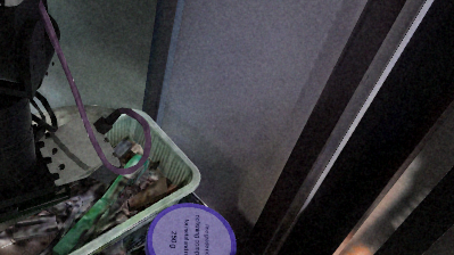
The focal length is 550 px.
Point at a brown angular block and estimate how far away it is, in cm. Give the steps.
Location: (141, 198)
Edges: (127, 204), (167, 184)
Span in the image = sqrt((167 - 127)**2 + (204 - 184)**2) = 45 px
True span ~ 5.4 cm
Depth = focal length * true span / span in the image = 550 * 5.4 / 45 = 66.0 cm
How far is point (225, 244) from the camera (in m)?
0.579
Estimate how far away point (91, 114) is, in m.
1.252
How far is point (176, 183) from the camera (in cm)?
66.8
